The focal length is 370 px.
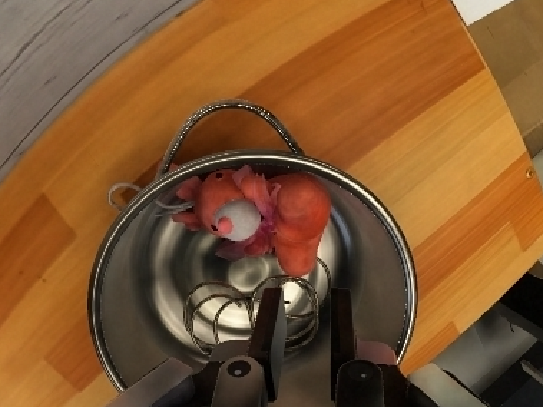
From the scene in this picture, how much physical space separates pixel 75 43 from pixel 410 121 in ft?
0.522

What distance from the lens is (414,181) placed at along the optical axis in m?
0.187

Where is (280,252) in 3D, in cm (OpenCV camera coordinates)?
(0.4, 2.2, 16.2)

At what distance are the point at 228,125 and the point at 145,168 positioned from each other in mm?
44

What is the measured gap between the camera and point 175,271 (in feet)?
0.576

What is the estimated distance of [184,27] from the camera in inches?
6.31

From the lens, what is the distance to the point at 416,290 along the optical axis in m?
0.126

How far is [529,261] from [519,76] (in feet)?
0.640

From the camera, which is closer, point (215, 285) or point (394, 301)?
point (394, 301)

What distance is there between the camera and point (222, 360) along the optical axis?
0.101m

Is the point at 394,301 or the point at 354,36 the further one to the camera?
the point at 354,36

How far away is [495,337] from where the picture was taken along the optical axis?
0.917 metres

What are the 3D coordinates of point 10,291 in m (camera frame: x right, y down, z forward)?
(-0.148, 0.043, 0.168)

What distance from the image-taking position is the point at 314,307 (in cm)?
18.0

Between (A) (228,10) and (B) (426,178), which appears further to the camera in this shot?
(B) (426,178)

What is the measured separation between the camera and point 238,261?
178 mm

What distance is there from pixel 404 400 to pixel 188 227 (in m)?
0.123
